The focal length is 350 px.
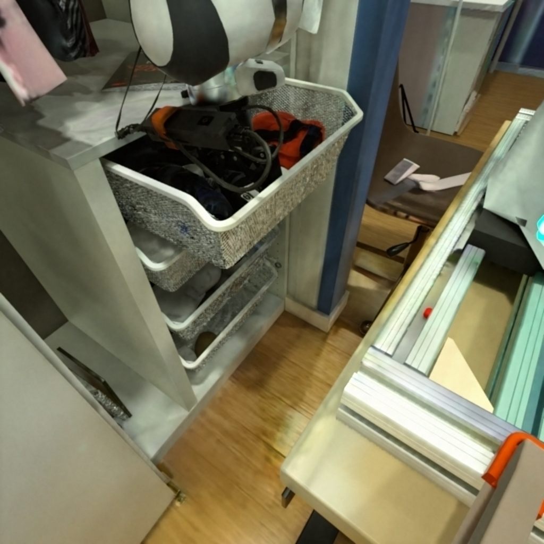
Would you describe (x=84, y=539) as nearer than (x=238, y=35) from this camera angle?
No

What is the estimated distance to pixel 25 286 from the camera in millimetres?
1056

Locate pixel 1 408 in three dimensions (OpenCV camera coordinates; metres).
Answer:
(-0.294, 0.149, 0.380)

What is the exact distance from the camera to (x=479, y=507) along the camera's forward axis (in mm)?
161

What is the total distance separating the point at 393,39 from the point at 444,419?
0.727 meters

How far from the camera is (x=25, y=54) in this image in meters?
0.333

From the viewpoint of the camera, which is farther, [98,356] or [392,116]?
[392,116]

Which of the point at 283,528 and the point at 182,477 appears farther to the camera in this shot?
the point at 182,477

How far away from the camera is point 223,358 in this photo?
1.135m

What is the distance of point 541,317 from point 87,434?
1.885 feet

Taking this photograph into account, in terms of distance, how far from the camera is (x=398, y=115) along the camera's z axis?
4.124ft

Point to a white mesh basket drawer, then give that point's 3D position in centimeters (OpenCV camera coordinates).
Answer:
(252, 306), at (-6.4, 11.6, 116.0)

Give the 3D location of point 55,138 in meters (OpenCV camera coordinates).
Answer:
(-0.287, -0.177, 0.463)

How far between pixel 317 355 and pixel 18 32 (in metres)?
1.097

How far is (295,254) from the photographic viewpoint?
1.134m

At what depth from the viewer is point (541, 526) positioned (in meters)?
0.167

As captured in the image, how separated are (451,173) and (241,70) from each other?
96.1 centimetres

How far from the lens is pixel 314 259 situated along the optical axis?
1.089m
